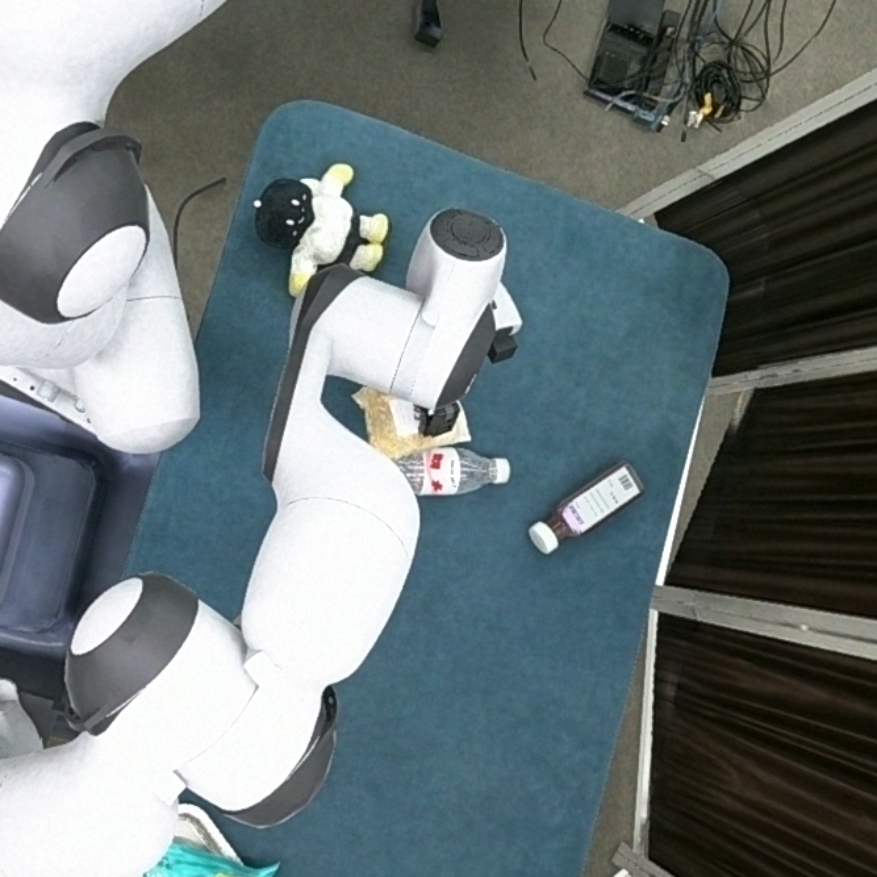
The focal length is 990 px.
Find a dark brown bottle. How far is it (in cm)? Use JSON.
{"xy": [622, 487], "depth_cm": 133.8}
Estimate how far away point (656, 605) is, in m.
2.113
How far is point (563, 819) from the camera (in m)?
1.358
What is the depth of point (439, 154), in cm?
134.2
